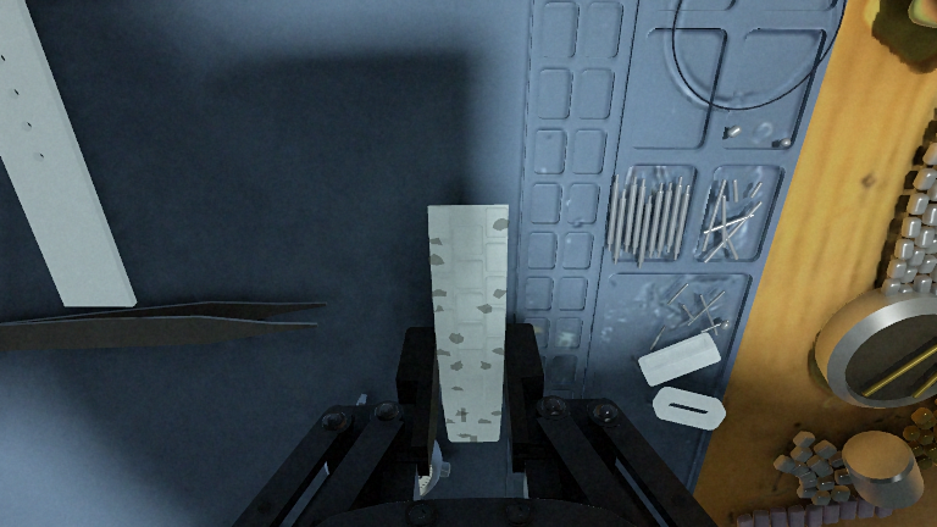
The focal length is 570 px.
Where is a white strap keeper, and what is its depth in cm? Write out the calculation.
Location: (709, 423)
Opposite edges: (653, 400), (724, 417)
Size in the image = sqrt((724 - 653)^2 + (417 - 400)^2) = 73 px
Physical size ≈ 2.1 cm
Depth = focal length * physical size / size in the image = 570 * 2.1 / 73 = 16.4 cm
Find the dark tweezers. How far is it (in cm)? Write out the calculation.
Location: (139, 322)
Opposite edges: (162, 306), (164, 344)
Size in the image = sqrt((164 - 162)^2 + (344 - 306)^2) = 38 px
Physical size ≈ 1.0 cm
Depth = focal length * physical size / size in the image = 570 * 1.0 / 38 = 15.0 cm
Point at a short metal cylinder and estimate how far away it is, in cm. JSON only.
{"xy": [898, 475], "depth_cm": 16.2}
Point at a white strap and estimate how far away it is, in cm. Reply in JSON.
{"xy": [82, 218], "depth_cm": 13.3}
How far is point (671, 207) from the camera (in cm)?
13.8
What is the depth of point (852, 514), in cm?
19.2
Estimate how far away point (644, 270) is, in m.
0.145
